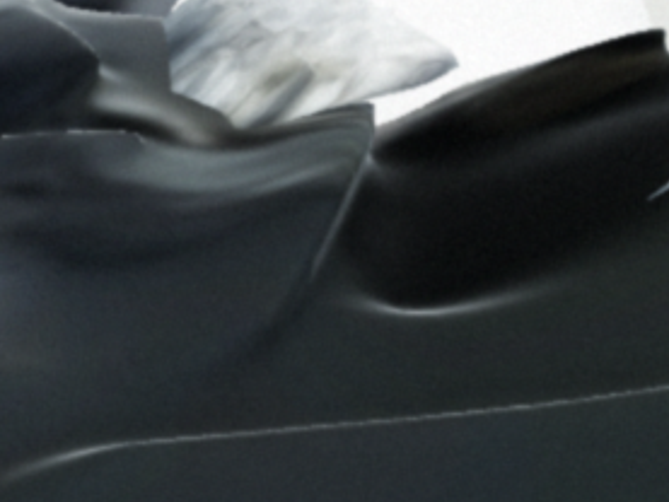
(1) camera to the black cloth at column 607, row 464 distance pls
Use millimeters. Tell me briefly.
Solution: 806 mm from the camera.
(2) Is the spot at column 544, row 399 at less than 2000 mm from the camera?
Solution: Yes.
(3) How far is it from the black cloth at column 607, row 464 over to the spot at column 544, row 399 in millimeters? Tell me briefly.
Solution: ~24 mm
